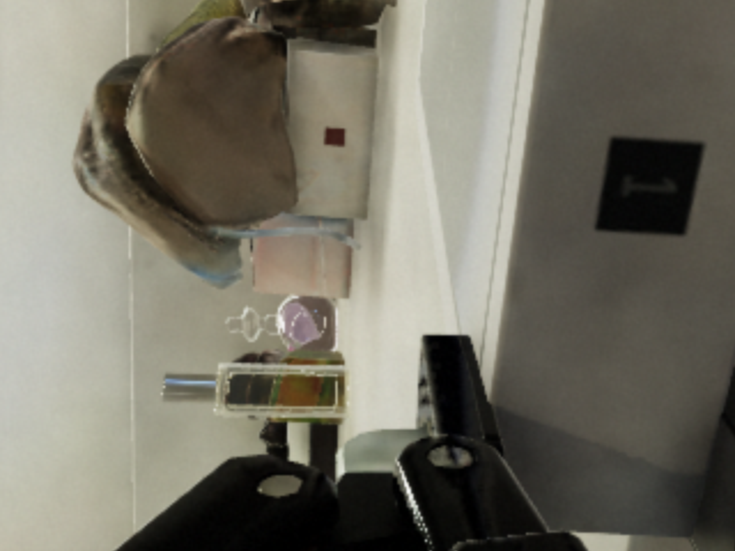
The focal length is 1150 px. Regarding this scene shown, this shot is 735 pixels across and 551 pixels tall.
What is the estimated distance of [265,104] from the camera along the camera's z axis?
60.7 centimetres

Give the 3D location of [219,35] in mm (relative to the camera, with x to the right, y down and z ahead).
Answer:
(-80, -129, 621)

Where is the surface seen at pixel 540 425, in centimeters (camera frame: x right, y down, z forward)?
(2.1, 1.9, 14.3)

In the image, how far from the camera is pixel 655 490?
147 mm

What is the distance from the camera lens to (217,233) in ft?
2.052

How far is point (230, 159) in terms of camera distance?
60.8 cm

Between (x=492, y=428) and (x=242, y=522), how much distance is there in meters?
0.037

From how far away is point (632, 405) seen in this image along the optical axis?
0.465 feet

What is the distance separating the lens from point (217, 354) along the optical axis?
88.1cm

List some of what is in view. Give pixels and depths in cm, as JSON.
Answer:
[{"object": "small purple container", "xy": [297, 320], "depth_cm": 82.1}, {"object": "perfume bottle", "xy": [233, 384], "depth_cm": 72.2}]

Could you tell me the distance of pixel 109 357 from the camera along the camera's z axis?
0.899 meters

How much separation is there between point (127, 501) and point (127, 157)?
418mm

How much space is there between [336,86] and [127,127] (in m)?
0.115

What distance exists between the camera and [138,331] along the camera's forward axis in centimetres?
86.7
